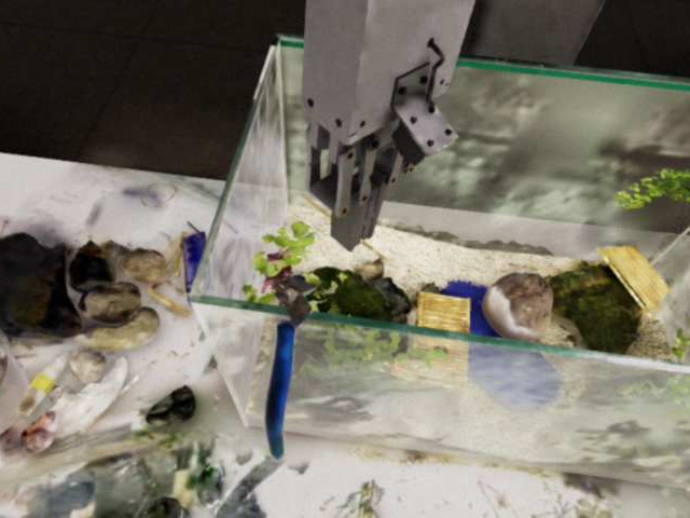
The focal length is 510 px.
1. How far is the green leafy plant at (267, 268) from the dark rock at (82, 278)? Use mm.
273 millimetres
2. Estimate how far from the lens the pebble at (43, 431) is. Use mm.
474 millimetres
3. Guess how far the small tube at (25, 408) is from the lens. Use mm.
484 millimetres
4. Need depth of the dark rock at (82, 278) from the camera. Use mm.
545 millimetres
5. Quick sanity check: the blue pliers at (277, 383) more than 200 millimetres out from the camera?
Yep
